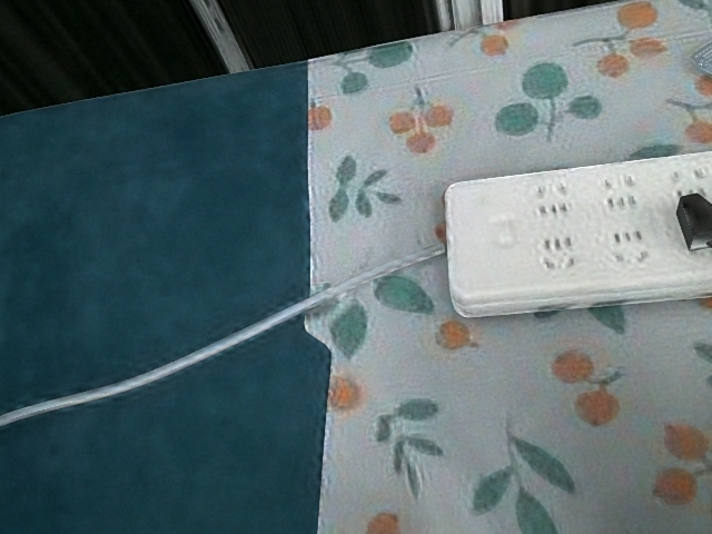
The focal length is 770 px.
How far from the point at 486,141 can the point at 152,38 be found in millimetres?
715

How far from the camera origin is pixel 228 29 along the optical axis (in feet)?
3.684

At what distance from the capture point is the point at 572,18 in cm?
58.8

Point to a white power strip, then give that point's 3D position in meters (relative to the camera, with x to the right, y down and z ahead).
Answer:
(552, 233), at (0.123, -0.021, 0.480)

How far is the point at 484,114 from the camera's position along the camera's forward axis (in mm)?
566

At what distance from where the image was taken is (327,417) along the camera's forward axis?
0.488 meters

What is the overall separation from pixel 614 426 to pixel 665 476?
0.124ft

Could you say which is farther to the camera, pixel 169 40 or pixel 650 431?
pixel 169 40

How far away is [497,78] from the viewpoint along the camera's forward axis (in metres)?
0.578

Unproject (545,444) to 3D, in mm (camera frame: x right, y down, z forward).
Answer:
(111, 104, 452)

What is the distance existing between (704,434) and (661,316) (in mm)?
74

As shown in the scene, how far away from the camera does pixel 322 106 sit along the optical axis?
603mm

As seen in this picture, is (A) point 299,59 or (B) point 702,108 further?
(A) point 299,59

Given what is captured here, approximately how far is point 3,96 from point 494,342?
0.940m

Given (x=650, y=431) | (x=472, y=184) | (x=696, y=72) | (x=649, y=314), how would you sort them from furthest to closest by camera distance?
(x=696, y=72) → (x=472, y=184) → (x=649, y=314) → (x=650, y=431)

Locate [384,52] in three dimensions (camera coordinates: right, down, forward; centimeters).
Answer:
(2.3, -17.1, 61.4)

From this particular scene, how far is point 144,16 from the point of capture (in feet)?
3.511

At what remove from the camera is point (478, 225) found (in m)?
0.494
